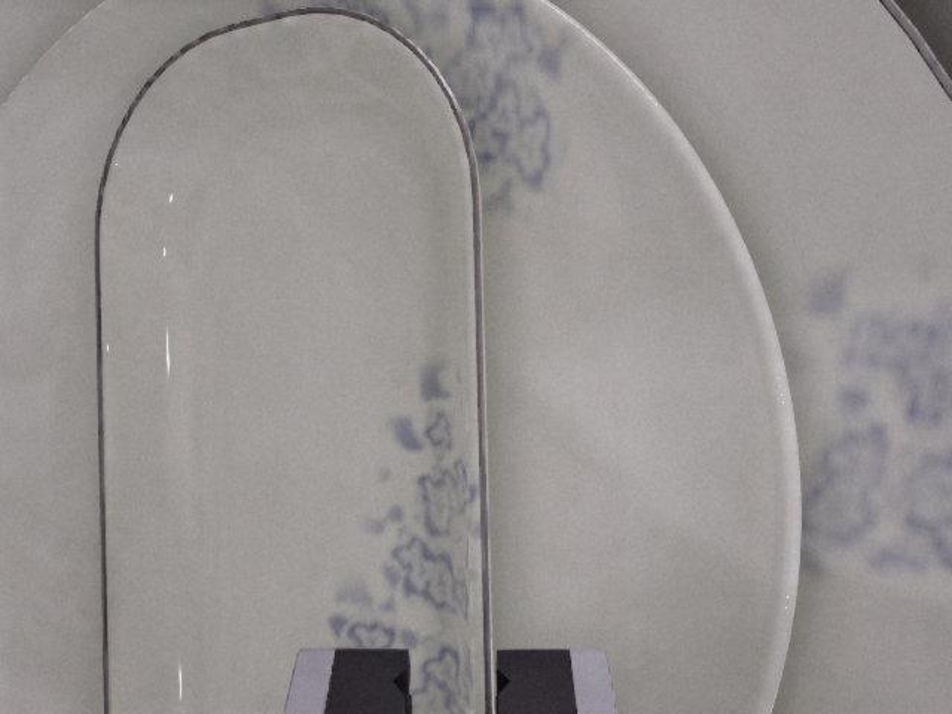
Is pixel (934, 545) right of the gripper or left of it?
right
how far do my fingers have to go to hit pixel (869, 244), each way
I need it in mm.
58 mm right / 54 mm up / 27 mm forward
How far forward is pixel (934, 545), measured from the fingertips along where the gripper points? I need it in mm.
6 mm
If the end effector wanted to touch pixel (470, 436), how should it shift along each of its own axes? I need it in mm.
2 mm right / 22 mm up / 28 mm forward
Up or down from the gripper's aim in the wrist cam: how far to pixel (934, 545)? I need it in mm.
18 mm up
